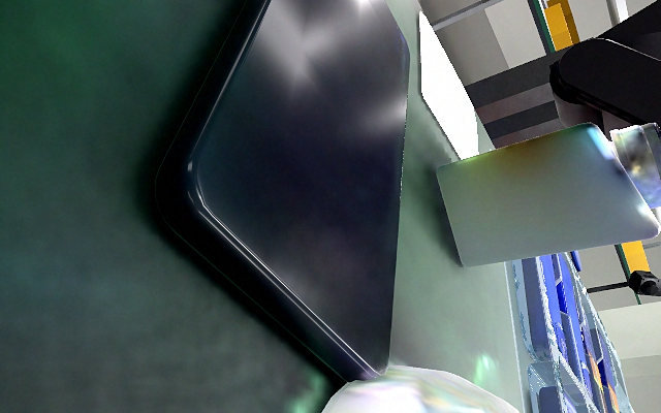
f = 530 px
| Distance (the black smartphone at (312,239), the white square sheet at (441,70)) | 23.1 centimeters |
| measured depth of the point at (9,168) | 8.1 centimeters |
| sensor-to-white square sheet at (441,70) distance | 33.0 centimeters |
